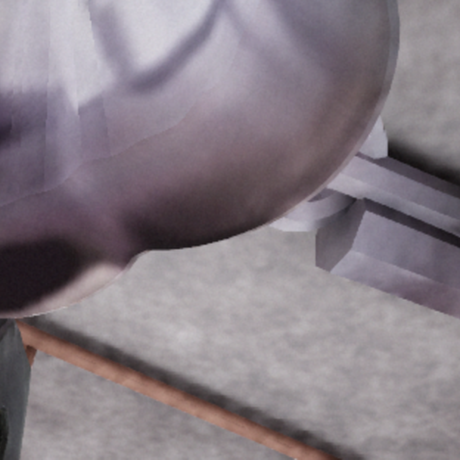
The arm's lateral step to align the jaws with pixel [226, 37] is 0.3 inches to the left.
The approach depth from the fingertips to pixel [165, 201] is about 2.1 inches.
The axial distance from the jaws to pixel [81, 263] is 2.3 inches.
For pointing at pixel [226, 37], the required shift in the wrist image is up.
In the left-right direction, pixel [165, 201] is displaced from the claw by 0.8 inches to the left.
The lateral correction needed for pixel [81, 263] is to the left.
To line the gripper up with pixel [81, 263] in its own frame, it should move 1.6 inches to the left and 0.7 inches down.
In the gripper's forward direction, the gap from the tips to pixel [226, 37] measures 2.1 inches.
